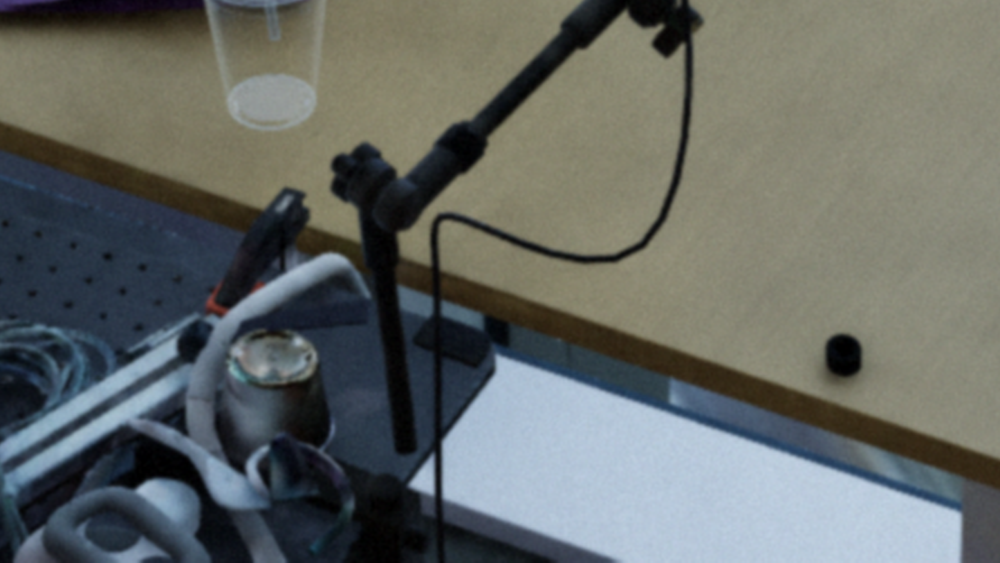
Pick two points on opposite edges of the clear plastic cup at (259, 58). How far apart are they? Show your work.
Actual size ~ 6.7 cm
Edges: (217, 62), (320, 54)
Size in pixels = sqrt((320 - 217)**2 + (62 - 54)**2) = 103 px
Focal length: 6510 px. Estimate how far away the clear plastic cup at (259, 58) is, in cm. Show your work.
Distance = focal length * actual size / size in pixels = 6510 * 6.7 / 103 = 423.5 cm
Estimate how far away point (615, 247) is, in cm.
413.6
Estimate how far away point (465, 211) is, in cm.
417.2
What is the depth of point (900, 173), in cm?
418.2
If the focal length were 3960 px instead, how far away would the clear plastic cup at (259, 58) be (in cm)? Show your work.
Distance = focal length * actual size / size in pixels = 3960 * 6.7 / 103 = 257.6 cm
